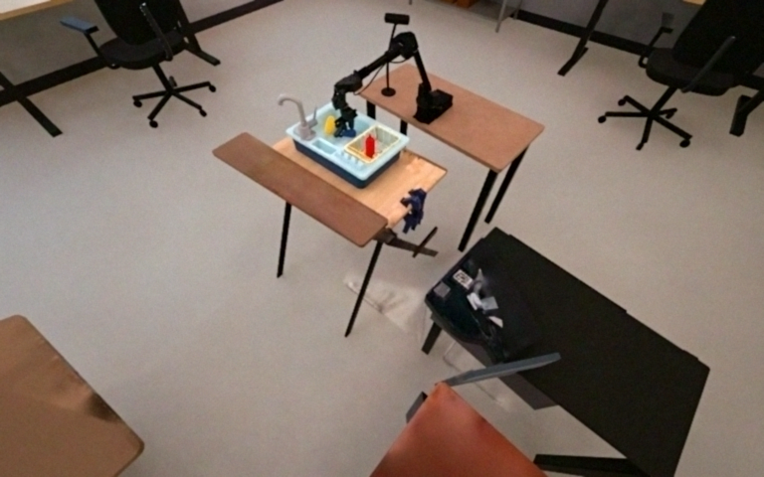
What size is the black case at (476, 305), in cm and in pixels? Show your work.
Actual size ≈ 30.0 cm
Opposite edges: (452, 265), (508, 357)
Apparent size = √((508 − 452)² + (357 − 265)²) = 108 px
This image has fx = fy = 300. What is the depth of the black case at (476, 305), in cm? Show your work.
Depth = focal length × actual size / apparent size = 300 × 30.0 / 108 = 83.3 cm
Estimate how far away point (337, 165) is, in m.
1.07
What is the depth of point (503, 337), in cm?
84.6
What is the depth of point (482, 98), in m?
1.45
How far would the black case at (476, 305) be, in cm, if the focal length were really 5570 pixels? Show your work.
Depth = focal length × actual size / apparent size = 5570 × 30.0 / 108 = 1547.2 cm
